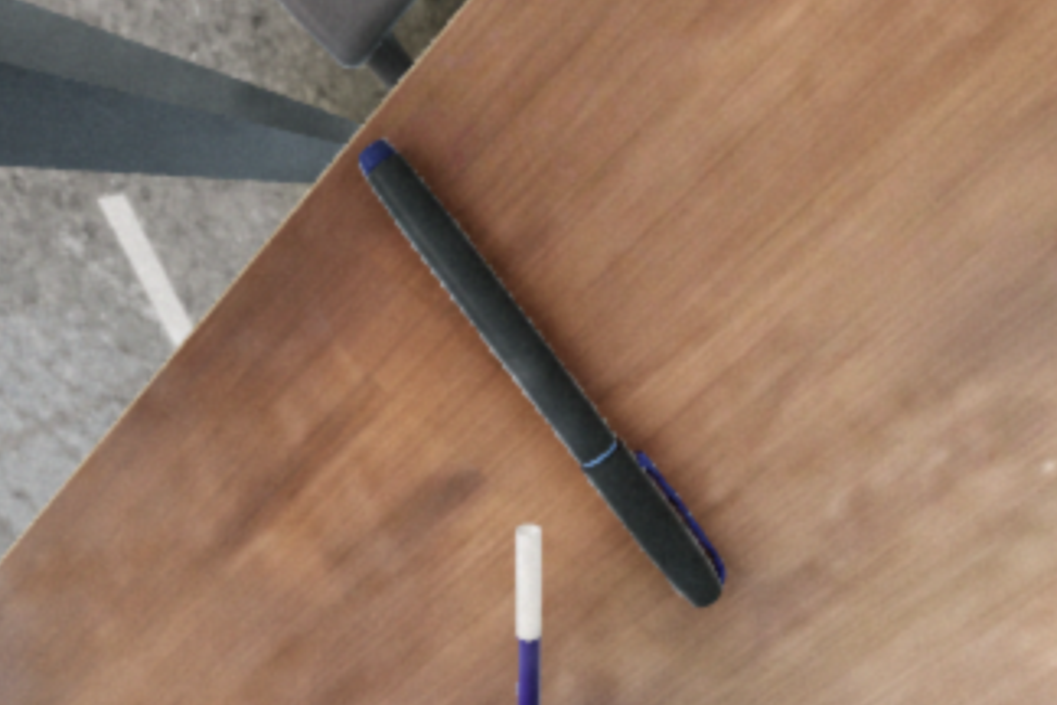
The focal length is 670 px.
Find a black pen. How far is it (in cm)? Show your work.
Position in the image: (432, 220)
Edge pixels: (368, 146), (601, 456)
Size in pixels = √((601 - 368)² + (456 - 146)²) = 388 px
Actual size ≈ 9.4 cm
Depth = focal length × actual size / size in pixels = 670 × 9.4 / 388 = 16.2 cm
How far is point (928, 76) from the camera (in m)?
0.155
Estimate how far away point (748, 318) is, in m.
0.174
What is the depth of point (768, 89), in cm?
15.8
